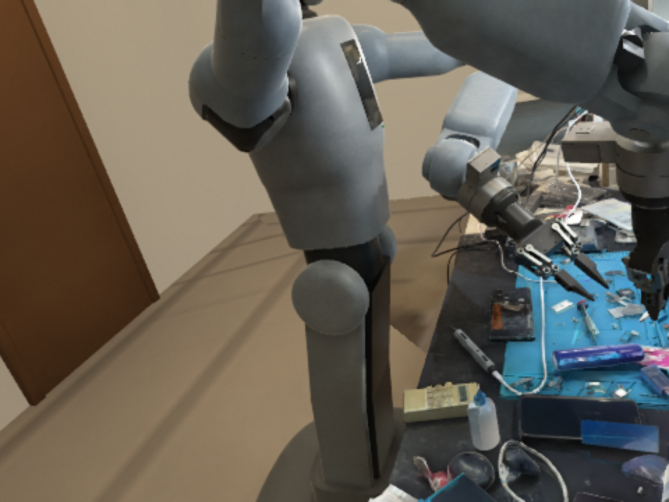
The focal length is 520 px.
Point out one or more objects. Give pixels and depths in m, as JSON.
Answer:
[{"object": "pink card", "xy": [657, 359], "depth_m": 0.753}, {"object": "cream handheld gadget", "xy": [455, 402], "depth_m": 0.761}]

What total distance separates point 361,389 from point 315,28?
667 millimetres

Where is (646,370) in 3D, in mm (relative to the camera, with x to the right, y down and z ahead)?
(445, 170, 732)

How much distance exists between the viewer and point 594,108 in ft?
1.515

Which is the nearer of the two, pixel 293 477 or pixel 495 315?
pixel 495 315

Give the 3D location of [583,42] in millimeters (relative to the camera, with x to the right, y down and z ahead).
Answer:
(199, -166, 412)

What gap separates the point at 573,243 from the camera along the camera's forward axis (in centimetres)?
76.2

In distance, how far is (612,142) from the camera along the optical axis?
0.515 metres

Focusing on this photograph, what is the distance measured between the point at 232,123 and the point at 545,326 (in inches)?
24.47

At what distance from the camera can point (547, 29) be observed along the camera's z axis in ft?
1.331

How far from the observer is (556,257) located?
3.626 ft

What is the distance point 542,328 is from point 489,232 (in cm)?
43.5

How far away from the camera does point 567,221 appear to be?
1185mm

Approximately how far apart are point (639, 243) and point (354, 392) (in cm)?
64.3

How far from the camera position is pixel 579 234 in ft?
3.646

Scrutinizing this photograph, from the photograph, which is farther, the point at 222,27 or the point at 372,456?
the point at 372,456

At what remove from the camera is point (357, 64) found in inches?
33.69

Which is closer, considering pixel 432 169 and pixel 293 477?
pixel 432 169
